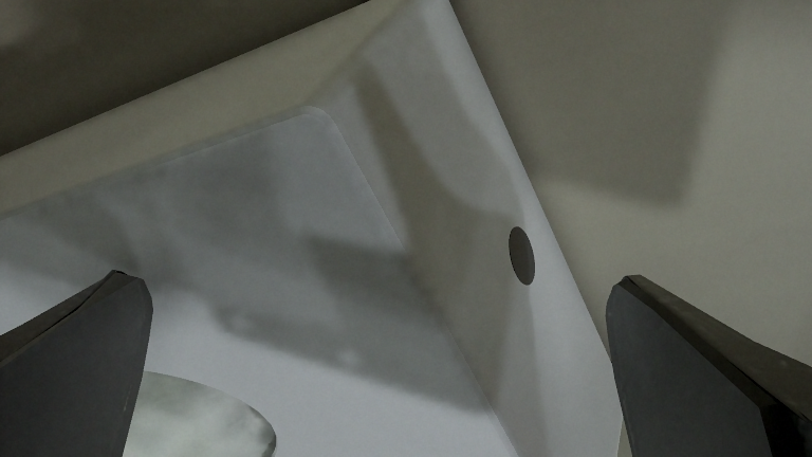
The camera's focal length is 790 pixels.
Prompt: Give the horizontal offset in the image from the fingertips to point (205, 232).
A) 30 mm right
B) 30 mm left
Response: B

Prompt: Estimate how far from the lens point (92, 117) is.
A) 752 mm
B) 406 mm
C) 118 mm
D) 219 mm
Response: D

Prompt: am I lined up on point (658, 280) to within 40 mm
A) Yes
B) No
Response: B

